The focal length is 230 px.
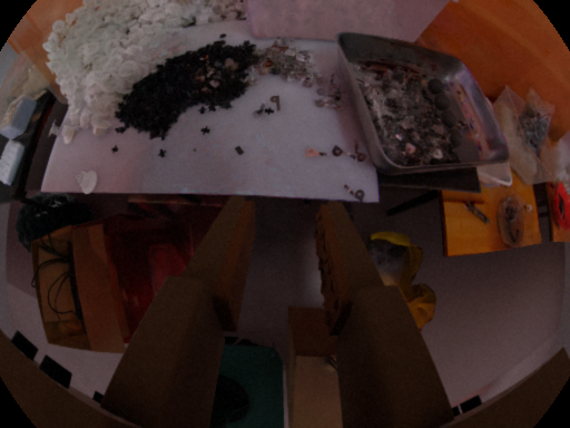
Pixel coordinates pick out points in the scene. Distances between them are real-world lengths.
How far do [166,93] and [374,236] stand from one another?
0.802 meters

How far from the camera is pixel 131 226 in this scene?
61.3cm

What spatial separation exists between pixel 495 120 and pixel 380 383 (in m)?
0.390

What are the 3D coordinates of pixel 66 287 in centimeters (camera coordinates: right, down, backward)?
(-63.9, 21.3, -41.4)

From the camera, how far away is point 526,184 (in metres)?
0.506

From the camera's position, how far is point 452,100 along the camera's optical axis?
0.265 metres

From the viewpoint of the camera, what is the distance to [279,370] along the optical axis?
2.145 ft

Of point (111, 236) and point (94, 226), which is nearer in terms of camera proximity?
point (94, 226)

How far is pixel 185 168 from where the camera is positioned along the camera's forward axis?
0.228 m

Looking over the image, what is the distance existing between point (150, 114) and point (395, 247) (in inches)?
34.33

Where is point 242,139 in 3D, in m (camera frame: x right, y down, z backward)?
(-0.047, -0.081, -0.235)

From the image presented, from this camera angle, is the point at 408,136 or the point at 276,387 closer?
the point at 408,136

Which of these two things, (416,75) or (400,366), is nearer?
(400,366)

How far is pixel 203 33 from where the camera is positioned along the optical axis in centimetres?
27.5

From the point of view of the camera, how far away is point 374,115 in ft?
0.725

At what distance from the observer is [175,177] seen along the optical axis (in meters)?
0.226

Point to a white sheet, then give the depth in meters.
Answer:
[318,178], 0.227 meters

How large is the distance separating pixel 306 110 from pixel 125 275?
65.3 cm
